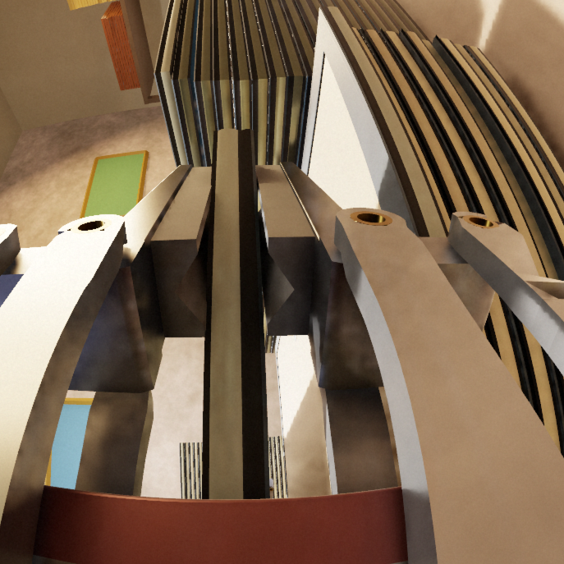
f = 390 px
The z-distance from the camera to the long board at 228,348 is 0.07 m.
The 3D distance between the long board at 228,348 and the spot at 158,259 comes to 0.02 m.
In this image, the spot at 194,182 is behind the spot at 168,328 by roughly 0.03 m.
The distance from the spot at 309,181 to the spot at 168,328 is 0.05 m.
The distance from the camera to the spot at 532,392 is 0.10 m.
